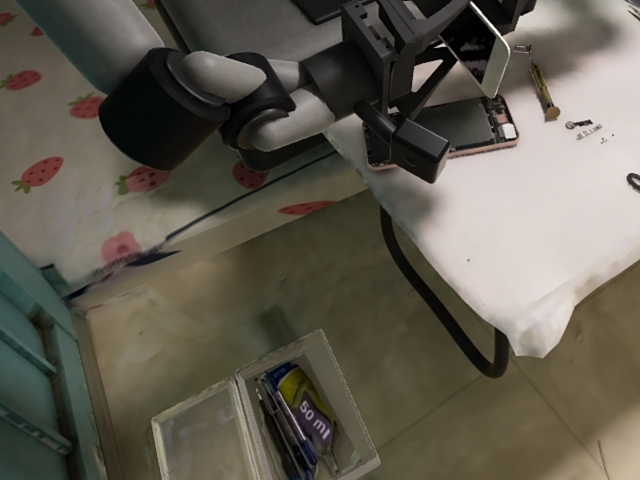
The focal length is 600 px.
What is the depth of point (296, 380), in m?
0.707
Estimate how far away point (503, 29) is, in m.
0.589
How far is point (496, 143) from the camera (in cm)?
61.5
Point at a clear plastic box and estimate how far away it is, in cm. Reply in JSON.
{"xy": [214, 461], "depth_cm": 66.3}
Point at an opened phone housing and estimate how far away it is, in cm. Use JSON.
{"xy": [507, 115], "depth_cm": 64.8}
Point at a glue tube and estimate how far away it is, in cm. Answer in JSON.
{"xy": [317, 424], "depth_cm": 66.4}
